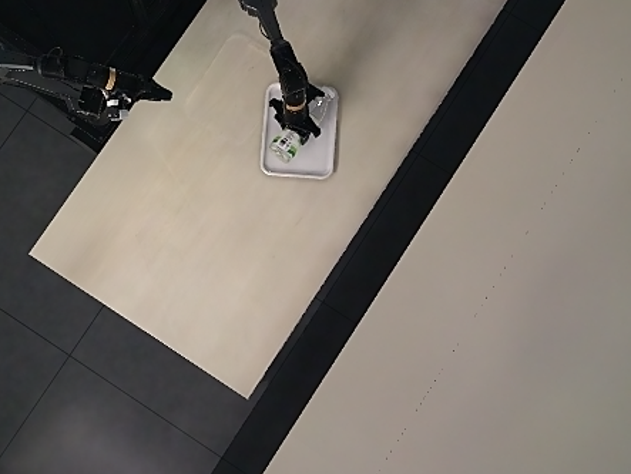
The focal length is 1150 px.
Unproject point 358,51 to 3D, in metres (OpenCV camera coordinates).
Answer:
(0.118, -0.512, 3.165)

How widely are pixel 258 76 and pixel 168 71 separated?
0.25 m

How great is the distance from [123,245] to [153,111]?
1.239 feet

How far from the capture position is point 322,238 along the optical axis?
3.08m

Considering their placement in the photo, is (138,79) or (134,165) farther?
(134,165)

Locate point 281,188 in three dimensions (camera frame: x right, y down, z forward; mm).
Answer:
(-92, -131, 3095)

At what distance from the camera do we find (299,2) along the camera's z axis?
3.19 meters

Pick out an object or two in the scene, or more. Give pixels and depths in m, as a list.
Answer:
- clear bottle [288,144]: 3.017 m

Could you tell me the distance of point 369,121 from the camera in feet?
10.28

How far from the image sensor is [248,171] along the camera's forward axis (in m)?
3.10

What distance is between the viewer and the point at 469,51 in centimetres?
317.3

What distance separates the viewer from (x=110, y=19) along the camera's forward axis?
10.418 feet

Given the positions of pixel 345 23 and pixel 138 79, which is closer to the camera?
pixel 138 79

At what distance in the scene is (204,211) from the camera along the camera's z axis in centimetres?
307.9

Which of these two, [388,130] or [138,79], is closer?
[138,79]

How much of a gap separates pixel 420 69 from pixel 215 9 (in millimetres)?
593

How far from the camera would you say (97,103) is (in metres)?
2.94

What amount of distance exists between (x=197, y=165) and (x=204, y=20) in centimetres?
41.5
